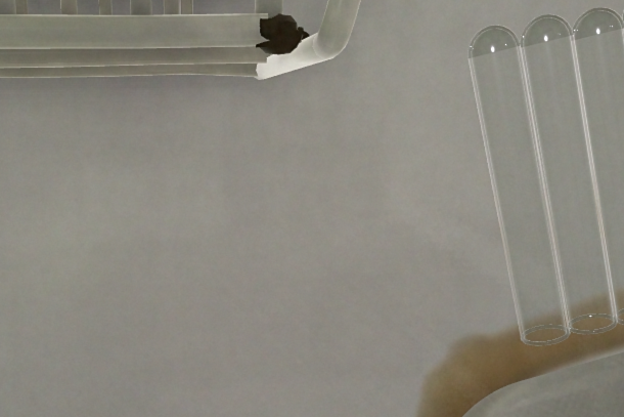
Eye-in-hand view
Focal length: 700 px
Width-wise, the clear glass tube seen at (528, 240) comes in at 1.1 centimeters.
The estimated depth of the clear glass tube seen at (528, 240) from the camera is 15.5 centimeters.
